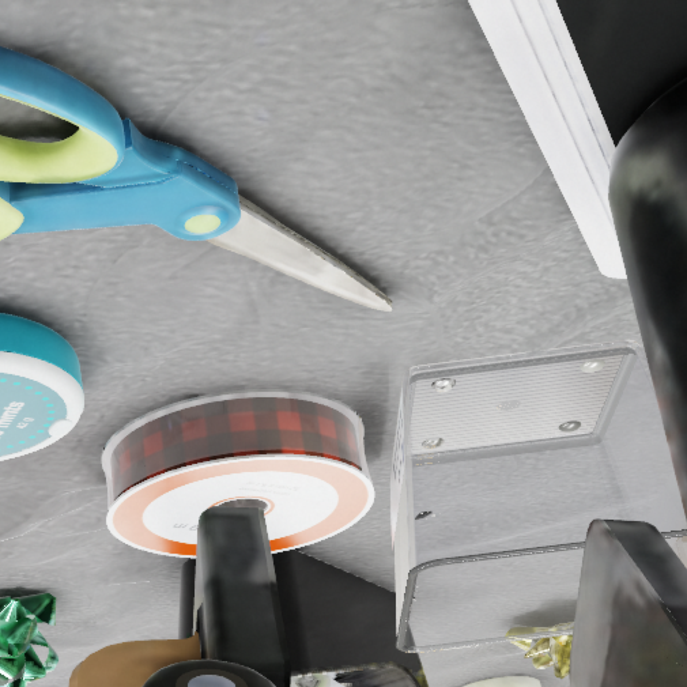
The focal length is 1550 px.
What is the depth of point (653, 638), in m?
0.148
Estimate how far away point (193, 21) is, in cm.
35.8
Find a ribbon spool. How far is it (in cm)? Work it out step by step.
Position in the image: (297, 482)
Opposite edges: (106, 482), (365, 463)
Size in the image = √((365 − 106)² + (482 − 463)²) = 260 px
True size ≈ 9.3 cm
Depth = focal length × true size ÷ size in the image = 1550 × 9.3 ÷ 260 = 55.4 cm
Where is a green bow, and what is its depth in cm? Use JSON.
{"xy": [2, 646], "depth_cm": 69.7}
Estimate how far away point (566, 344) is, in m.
0.525
